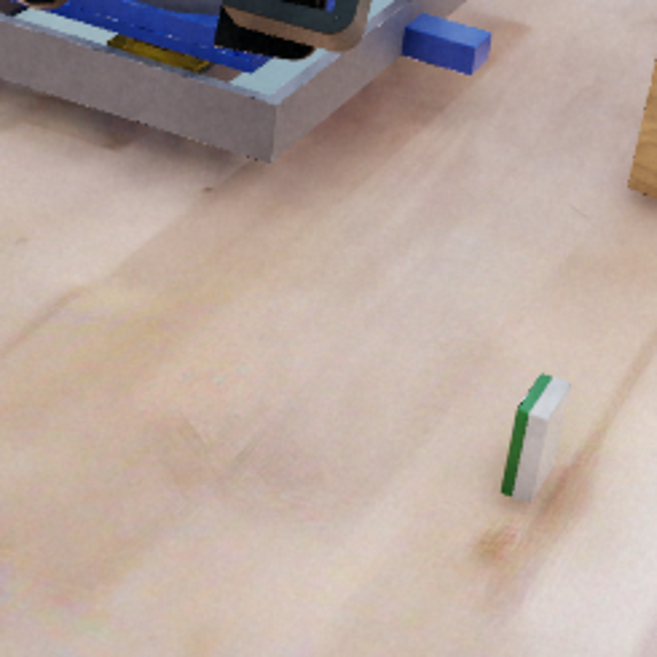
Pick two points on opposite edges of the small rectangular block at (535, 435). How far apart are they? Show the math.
True size ≈ 4.1 cm
Opposite edges: (521, 500), (548, 375)
Size in pixels = √((548 − 521)² + (500 − 375)²) = 128 px
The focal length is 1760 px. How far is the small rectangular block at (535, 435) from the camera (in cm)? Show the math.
Depth = focal length × true size ÷ size in pixels = 1760 × 4.1 ÷ 128 = 56.4 cm
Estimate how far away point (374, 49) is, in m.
0.748
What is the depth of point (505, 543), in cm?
54.6
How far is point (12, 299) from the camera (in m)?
0.625
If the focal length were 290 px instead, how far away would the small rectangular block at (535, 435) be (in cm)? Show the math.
Depth = focal length × true size ÷ size in pixels = 290 × 4.1 ÷ 128 = 9.3 cm
